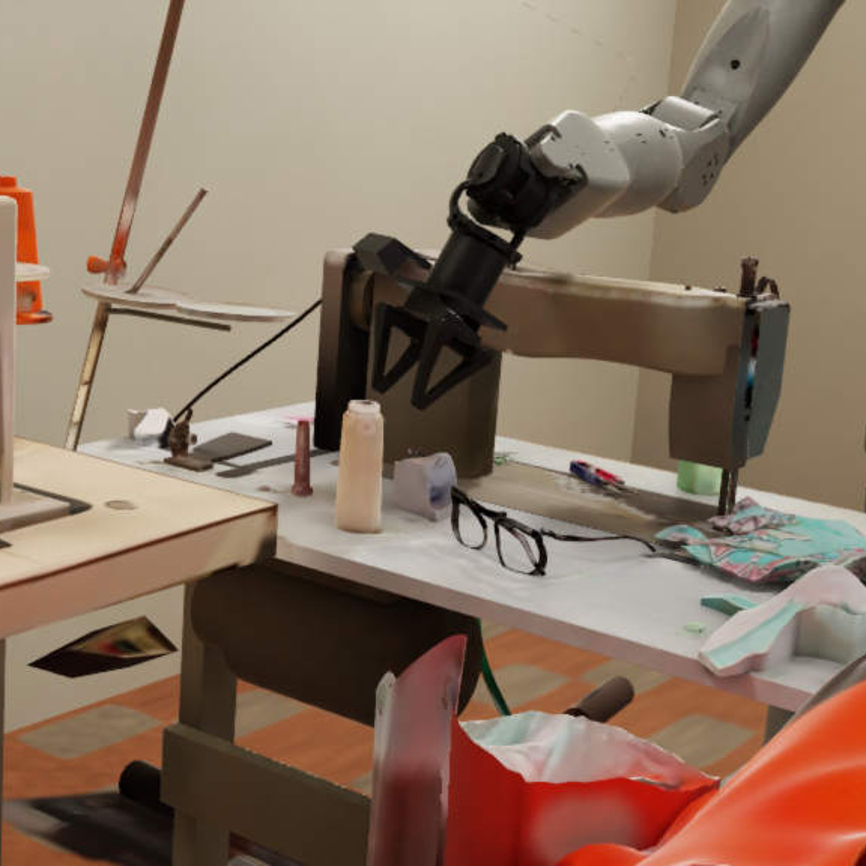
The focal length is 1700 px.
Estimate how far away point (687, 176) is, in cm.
181.0
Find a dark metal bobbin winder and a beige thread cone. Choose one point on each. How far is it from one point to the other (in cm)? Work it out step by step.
Dark metal bobbin winder: at (202, 460), depth ≈ 173.1 cm
Beige thread cone: at (366, 414), depth ≈ 149.7 cm
Offset across the image ≈ 16.2 cm
Depth offset = 173.1 - 149.7 = 23.4 cm
Total distance = √(offset across the image² + depth offset²) = √(16.2² + 23.4²) = 28.5 cm
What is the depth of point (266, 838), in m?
1.827
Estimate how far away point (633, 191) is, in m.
1.669
